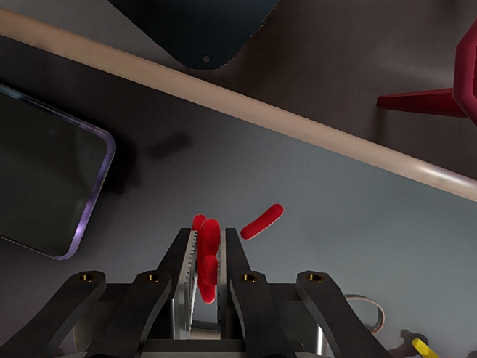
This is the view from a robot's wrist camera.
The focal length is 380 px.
Is the black rounded slab at pixel (1,184) inside 7.9cm of the manipulator's finger tips? Answer yes or no.
no
